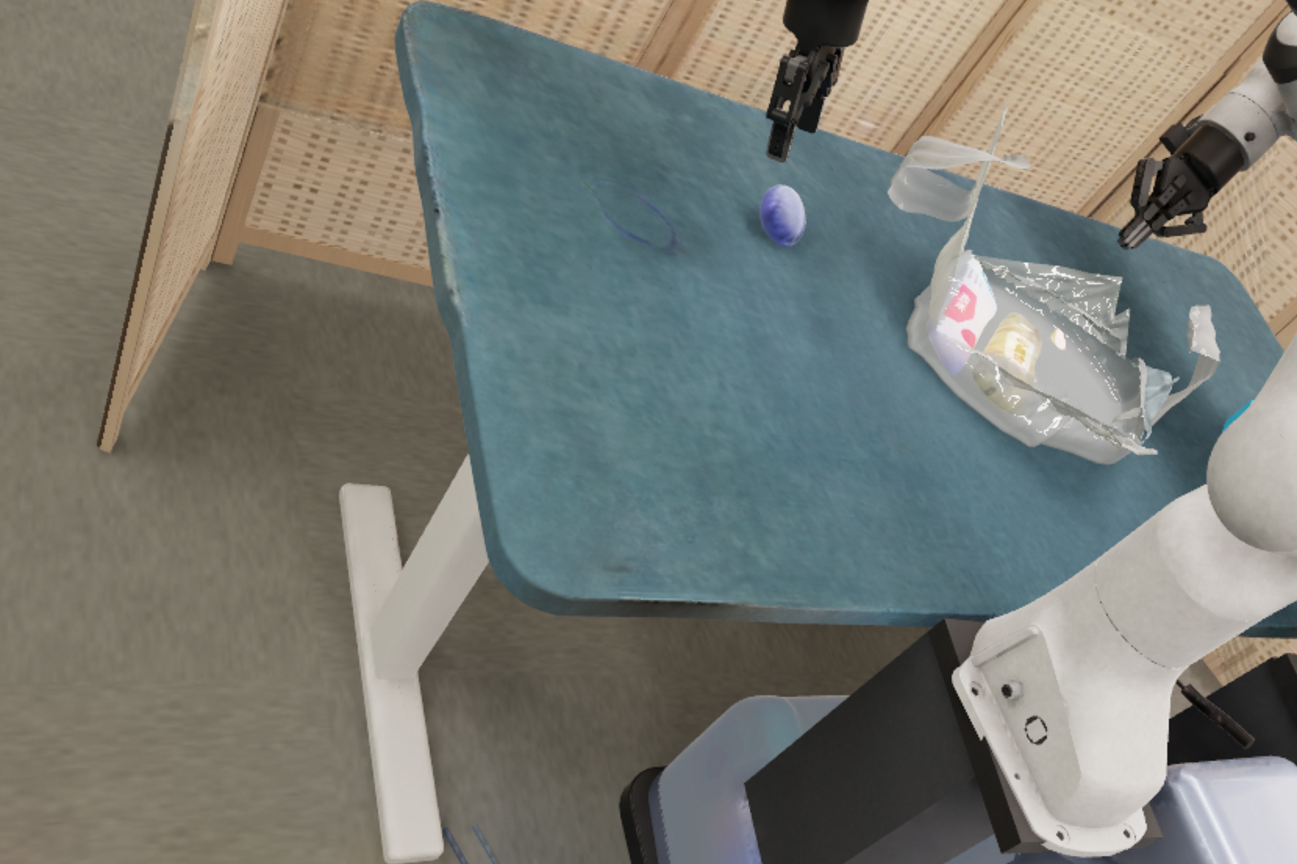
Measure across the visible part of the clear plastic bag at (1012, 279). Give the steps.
Physical size ~ 42.5 cm
Endpoints: (900, 166), (1154, 422)
Size in pixels = sqrt((1154 - 900)**2 + (422 - 166)**2) = 361 px
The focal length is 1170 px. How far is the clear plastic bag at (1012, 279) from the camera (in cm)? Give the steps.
Distance from the camera = focal length * physical size / size in pixels = 1170 * 42.5 / 361 = 137.7 cm
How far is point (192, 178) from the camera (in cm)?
134.9
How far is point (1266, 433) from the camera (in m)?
0.737
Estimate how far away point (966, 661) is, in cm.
100.0
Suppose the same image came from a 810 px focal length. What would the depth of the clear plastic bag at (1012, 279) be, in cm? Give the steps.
Distance from the camera = focal length * physical size / size in pixels = 810 * 42.5 / 361 = 95.4 cm
